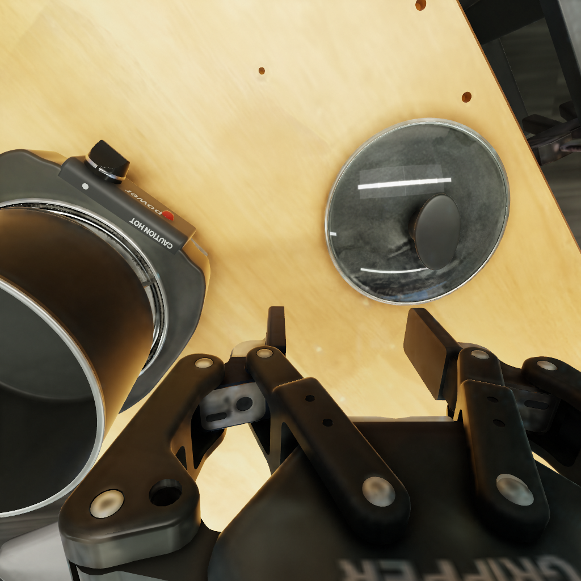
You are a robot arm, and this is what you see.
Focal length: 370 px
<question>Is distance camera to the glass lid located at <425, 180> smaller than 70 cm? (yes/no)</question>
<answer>Yes</answer>
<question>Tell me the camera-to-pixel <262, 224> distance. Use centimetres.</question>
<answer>34.2 cm</answer>
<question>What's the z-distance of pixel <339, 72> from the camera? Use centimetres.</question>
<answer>29.9 cm</answer>
